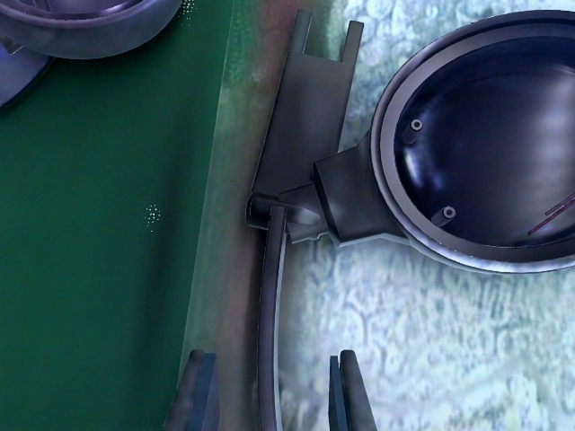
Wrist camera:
In image space, the end effector points at the black headphone near x=505, y=136 after moving up.
The distance from the fingertips to the spot at pixel x=405, y=275 is 0.066 m.
From the end effector fingertips to the spot at pixel x=459, y=307 it is 0.075 m.
Projected onto the approach axis, the distance from the fingertips to the black headphone near x=505, y=136 comes to 0.071 m.
